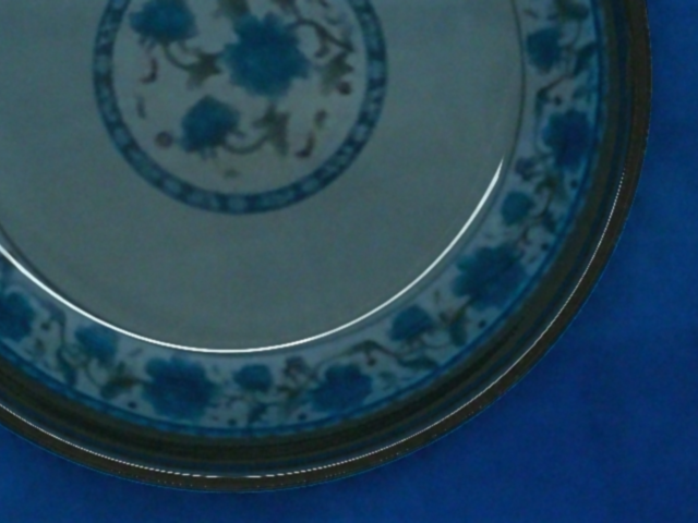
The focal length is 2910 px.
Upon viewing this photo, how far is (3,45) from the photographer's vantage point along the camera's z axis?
53.5cm

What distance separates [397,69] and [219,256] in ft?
0.157

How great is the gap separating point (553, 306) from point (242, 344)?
5.8cm

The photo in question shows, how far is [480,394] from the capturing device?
0.520m

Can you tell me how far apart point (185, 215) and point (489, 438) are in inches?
2.79

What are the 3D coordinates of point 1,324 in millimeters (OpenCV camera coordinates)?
(-63, 11, 526)

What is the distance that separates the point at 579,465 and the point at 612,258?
0.039 metres

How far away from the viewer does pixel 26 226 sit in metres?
0.533

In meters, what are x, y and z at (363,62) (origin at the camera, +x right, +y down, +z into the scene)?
(0.003, -0.037, 0.539)

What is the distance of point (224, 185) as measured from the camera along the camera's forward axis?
53.6 centimetres

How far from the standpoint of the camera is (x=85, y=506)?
1.776ft

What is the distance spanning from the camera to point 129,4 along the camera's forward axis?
0.537m

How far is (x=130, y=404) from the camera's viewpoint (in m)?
0.526

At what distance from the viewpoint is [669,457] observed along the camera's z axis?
548 mm

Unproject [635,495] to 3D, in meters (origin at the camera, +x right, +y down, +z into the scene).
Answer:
(0.054, 0.044, 0.547)

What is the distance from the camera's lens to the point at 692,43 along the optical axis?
552mm

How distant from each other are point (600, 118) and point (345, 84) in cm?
4.8

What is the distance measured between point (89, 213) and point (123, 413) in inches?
1.50
